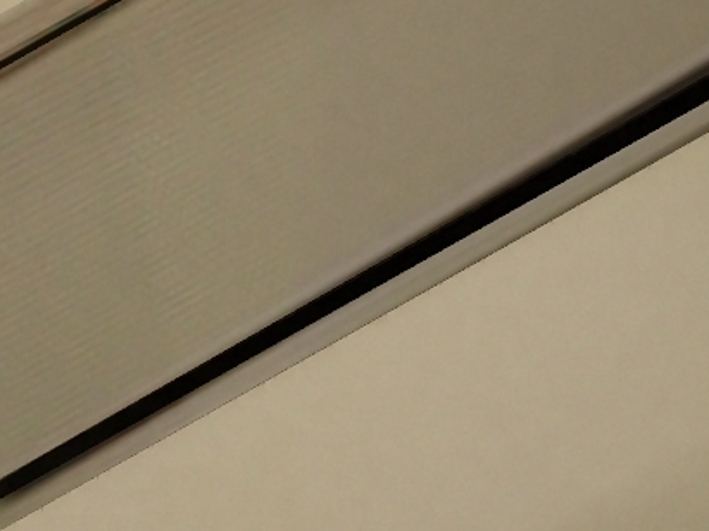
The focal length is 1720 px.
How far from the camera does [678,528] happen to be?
1.597ft

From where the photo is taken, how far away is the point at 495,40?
50.6 centimetres

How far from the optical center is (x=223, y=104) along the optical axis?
0.513m

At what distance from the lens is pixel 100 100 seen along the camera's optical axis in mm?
518

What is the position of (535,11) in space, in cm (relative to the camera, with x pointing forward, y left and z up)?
(50.5, -5.3, 7.5)

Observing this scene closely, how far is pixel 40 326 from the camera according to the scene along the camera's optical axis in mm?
512

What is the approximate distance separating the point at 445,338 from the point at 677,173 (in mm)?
83

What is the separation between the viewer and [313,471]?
1.648ft

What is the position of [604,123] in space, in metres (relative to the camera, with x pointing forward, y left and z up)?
(0.499, -0.073, 0.041)

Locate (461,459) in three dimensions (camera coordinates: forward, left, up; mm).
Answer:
(497, -31, -56)

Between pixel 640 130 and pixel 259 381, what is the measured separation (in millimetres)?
162

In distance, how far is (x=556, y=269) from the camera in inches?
19.68

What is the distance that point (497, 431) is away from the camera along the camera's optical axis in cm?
49.7

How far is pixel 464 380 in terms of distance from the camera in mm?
500
